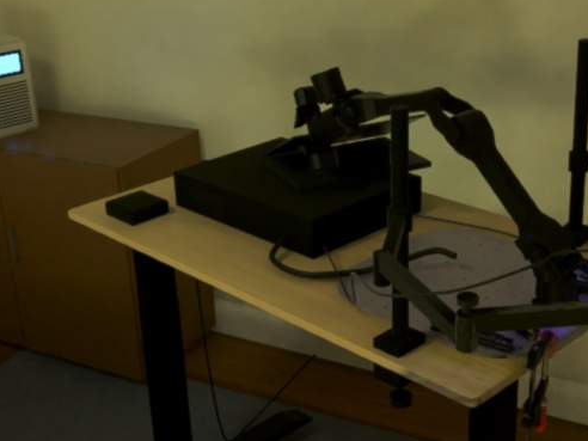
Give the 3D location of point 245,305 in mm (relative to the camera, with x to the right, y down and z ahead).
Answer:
(-181, 317, 3556)

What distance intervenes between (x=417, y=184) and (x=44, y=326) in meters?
1.796

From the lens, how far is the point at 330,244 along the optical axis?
201.3cm

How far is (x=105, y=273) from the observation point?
3.176m

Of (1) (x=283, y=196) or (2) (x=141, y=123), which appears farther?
(2) (x=141, y=123)

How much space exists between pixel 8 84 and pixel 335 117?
1.756m

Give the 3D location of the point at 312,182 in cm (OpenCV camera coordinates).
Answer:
(4.2, -8.6, 212.6)

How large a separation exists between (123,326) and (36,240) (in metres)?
0.433

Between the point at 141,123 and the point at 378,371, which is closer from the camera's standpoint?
the point at 378,371

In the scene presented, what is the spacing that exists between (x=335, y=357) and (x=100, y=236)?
944 mm

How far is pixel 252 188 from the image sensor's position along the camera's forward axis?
215.0cm

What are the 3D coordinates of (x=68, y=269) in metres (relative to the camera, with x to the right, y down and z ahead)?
(-0.771, 0.168, 3.263)

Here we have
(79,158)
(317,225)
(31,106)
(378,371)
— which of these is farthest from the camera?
(31,106)

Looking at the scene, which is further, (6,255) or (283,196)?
(6,255)

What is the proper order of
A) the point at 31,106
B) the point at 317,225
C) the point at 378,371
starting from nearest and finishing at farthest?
the point at 378,371, the point at 317,225, the point at 31,106

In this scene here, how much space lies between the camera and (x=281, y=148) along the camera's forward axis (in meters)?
2.214

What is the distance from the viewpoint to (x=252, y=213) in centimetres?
209.5

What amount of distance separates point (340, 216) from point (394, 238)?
559mm

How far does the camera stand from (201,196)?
222.3 centimetres

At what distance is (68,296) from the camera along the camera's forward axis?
3315mm

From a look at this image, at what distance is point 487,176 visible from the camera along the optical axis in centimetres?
171.8

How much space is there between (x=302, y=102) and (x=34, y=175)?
1.456 meters

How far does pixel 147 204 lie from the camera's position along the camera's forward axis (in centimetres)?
222.9
